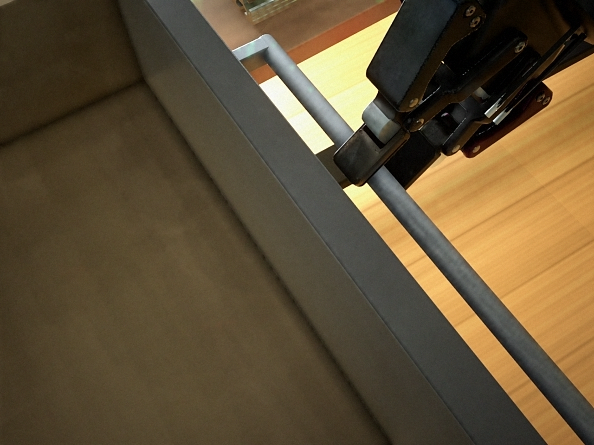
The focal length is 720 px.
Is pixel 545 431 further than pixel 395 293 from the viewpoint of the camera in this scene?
Yes

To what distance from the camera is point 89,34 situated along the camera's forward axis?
1.710 ft

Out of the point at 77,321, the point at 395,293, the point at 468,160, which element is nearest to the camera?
the point at 395,293

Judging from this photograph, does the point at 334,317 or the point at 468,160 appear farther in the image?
the point at 468,160

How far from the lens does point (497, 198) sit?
1339 mm

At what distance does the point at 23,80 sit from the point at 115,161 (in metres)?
0.09

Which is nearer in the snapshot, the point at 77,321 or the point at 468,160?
the point at 77,321

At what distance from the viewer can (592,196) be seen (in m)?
1.33

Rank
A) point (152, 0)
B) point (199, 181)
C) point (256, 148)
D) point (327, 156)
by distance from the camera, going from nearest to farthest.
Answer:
point (256, 148) → point (152, 0) → point (199, 181) → point (327, 156)

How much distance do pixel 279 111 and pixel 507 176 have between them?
108.0 centimetres

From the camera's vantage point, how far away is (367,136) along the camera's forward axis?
35.7 cm

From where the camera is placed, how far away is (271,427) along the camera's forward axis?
418mm

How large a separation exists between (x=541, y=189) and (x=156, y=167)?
990mm

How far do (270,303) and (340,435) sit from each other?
9.6cm

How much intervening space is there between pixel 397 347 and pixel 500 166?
1145mm

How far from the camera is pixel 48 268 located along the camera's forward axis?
488mm

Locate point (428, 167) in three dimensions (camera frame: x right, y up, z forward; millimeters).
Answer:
(71, 30, 385)

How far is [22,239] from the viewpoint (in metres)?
0.50

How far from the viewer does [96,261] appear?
48.9 cm

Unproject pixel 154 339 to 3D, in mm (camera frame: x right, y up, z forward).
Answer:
(-90, -74, 454)

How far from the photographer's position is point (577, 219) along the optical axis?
1.30 m

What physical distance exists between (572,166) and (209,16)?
973 millimetres

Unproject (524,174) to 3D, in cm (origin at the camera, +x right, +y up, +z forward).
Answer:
(43.4, 9.2, 136.4)
